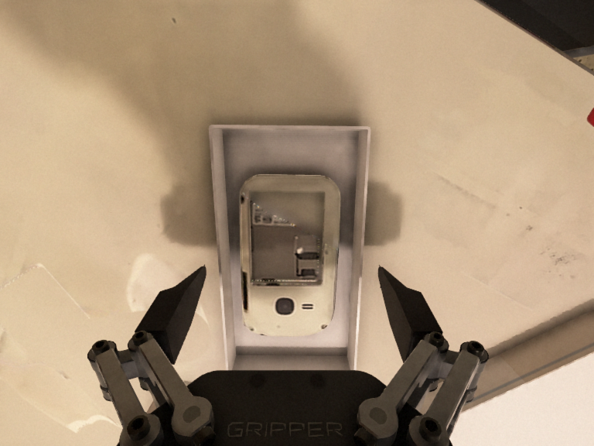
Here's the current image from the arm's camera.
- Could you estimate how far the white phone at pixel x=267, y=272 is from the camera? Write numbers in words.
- one hundred ninety-two millimetres
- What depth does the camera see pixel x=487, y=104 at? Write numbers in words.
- one hundred eighty-six millimetres
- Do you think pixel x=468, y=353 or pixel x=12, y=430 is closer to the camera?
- pixel x=468, y=353
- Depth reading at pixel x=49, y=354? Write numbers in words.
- two hundred thirty millimetres
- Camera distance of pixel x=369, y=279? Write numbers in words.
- two hundred fifteen millimetres
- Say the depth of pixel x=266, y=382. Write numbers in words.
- one hundred three millimetres
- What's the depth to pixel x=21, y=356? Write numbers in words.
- two hundred thirty millimetres
